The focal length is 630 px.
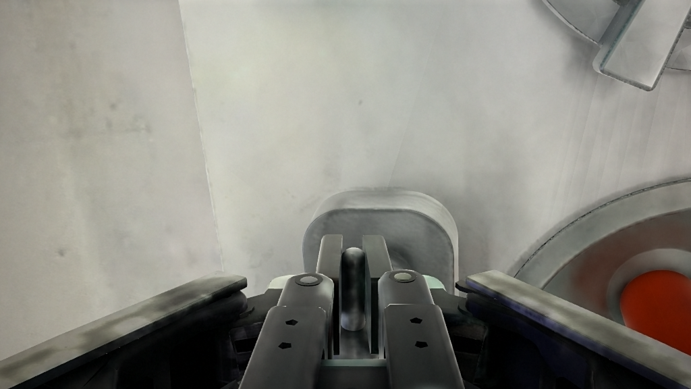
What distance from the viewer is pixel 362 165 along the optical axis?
0.236 m

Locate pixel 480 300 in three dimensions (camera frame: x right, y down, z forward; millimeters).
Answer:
(31, 24, 142)

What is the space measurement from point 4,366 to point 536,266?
0.180 metres

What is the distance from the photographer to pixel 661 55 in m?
0.177

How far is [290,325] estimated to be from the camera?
4.72 inches

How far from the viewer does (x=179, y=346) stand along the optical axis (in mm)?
142

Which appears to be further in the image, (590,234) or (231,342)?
(590,234)

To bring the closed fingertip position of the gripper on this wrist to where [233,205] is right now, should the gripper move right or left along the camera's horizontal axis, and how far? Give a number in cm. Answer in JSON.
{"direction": "left", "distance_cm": 4.8}

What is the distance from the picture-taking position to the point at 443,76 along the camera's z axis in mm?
218

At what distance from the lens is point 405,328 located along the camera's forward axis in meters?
0.118

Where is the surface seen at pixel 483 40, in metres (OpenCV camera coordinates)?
(0.046, -0.052, 0.211)

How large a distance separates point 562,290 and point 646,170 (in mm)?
91

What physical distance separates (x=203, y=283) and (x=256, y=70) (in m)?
0.108

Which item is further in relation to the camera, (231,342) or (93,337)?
(231,342)

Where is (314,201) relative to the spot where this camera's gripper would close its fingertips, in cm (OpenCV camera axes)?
(-1.4, -2.0, 4.8)

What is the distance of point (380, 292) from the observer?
0.146 metres

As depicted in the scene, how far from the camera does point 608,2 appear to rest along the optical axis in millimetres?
188

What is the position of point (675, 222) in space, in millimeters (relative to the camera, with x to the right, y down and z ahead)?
(144, 12, 273)

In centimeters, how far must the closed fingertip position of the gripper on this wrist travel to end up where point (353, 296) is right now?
1.4

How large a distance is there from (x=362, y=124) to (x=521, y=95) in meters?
0.057

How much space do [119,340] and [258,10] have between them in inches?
5.47

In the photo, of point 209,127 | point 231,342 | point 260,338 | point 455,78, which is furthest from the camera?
point 209,127

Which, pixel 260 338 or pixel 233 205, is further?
pixel 233 205

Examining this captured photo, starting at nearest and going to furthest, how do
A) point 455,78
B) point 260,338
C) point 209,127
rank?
1. point 260,338
2. point 455,78
3. point 209,127

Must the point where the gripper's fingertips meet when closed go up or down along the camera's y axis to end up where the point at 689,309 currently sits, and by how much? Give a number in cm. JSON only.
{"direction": "down", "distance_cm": 2.4}

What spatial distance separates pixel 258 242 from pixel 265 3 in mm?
95

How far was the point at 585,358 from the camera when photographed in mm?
121
